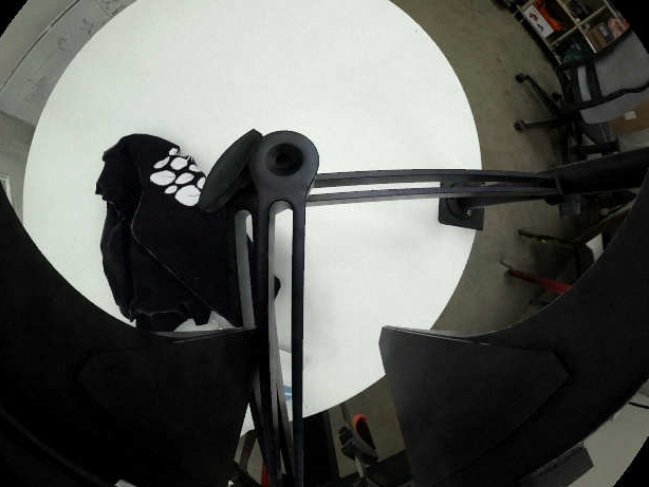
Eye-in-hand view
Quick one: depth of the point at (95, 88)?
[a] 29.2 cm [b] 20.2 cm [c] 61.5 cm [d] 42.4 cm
a
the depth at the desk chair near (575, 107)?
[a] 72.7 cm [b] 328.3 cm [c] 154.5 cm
a
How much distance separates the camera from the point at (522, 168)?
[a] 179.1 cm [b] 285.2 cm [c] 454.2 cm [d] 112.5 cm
d
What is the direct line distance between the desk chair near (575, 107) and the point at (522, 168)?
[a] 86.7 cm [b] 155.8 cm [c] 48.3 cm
c
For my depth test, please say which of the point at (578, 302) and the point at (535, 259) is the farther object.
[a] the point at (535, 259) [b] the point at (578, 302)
a
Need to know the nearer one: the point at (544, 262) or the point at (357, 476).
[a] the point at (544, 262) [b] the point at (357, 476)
b
